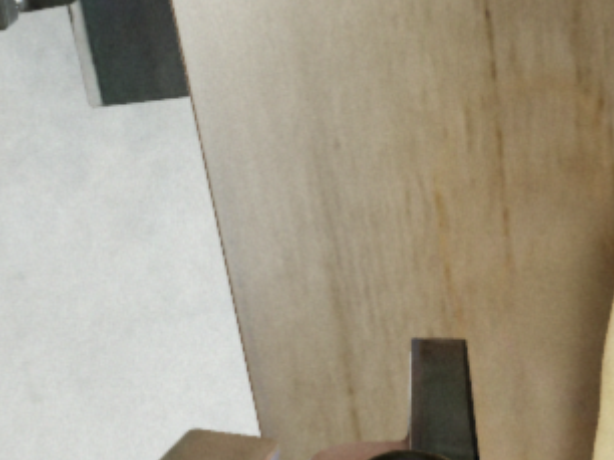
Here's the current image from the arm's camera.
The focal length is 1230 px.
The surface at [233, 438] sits 12.0 centimetres from the camera.
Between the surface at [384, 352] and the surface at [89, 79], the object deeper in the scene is the surface at [89, 79].
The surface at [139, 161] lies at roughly 100.9 centimetres from the camera.
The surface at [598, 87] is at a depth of 24.5 centimetres.
